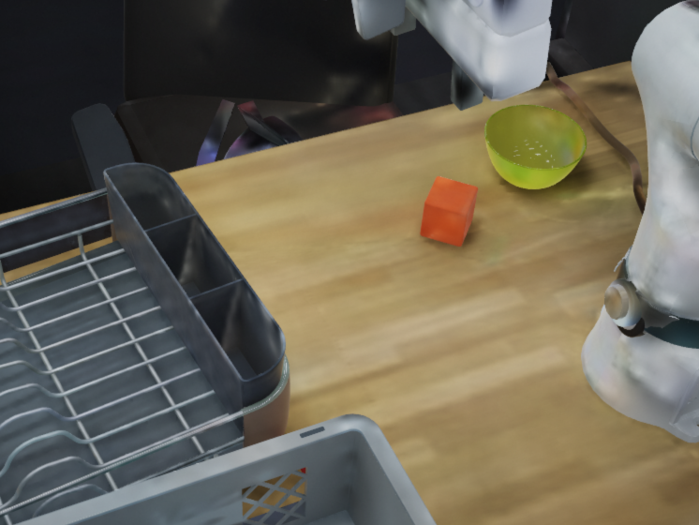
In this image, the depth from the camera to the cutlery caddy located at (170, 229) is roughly 44.5 inches.
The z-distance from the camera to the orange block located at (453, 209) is 51.7 inches.
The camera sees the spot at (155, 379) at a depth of 44.4 inches.
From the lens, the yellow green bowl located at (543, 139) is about 57.6 inches away.
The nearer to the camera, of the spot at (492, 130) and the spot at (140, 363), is the spot at (140, 363).
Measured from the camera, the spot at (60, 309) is 47.1 inches away.
